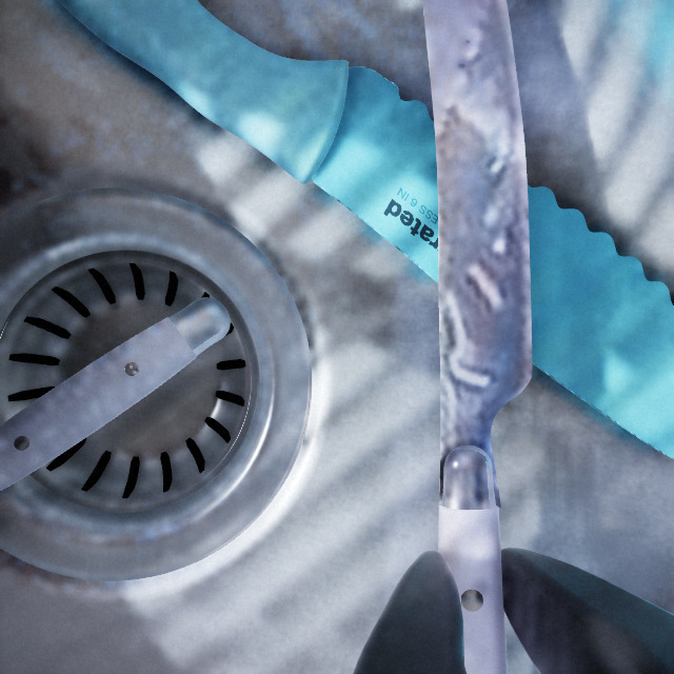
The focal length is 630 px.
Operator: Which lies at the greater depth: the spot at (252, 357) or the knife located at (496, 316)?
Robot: The spot at (252, 357).
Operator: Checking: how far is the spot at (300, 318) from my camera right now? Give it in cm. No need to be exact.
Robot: 19 centimeters.
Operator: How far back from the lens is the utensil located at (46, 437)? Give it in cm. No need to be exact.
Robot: 17 centimeters.
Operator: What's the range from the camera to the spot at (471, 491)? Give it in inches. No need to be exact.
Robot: 6 inches.
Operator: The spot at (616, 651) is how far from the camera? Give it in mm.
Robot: 98 millimeters.
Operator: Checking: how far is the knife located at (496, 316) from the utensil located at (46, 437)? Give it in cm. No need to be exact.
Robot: 12 centimeters.
